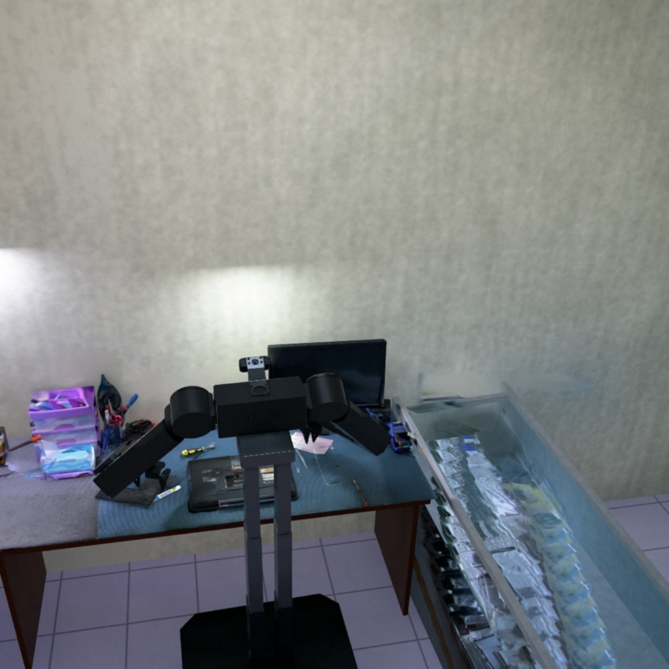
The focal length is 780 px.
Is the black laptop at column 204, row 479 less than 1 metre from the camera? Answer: No
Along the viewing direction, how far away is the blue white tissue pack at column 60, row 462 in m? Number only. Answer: 2.81
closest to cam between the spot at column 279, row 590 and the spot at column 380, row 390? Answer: spot at column 279, row 590
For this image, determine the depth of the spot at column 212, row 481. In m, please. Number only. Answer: 2.79
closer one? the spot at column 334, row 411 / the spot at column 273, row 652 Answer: spot at column 334, row 411
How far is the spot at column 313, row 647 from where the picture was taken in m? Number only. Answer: 2.82
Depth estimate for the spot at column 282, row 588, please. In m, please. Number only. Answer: 2.49
